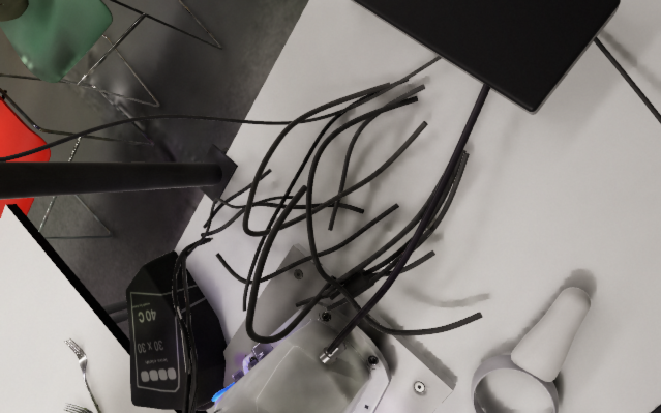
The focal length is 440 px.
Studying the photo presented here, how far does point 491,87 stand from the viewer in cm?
45.0

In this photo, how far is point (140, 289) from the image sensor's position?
25.61 inches

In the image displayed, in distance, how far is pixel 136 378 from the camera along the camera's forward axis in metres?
0.663

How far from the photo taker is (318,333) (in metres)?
0.527

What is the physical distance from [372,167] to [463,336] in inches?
8.91

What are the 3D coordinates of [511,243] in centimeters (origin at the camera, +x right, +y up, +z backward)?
(19.7, -4.0, -48.3)

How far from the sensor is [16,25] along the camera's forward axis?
1.335 metres

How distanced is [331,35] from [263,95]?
0.124m

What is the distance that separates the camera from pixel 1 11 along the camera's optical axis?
1221 millimetres

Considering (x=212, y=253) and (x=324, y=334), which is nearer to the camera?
(x=324, y=334)

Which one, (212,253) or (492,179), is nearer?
(492,179)

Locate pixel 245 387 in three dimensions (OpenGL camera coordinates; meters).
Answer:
(-0.095, -0.203, -0.499)

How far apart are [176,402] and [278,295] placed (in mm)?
215

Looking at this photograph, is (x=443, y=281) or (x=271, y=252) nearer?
(x=443, y=281)

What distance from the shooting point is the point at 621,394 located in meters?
0.447

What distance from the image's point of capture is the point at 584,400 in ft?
1.516

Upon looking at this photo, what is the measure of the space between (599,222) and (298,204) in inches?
13.76
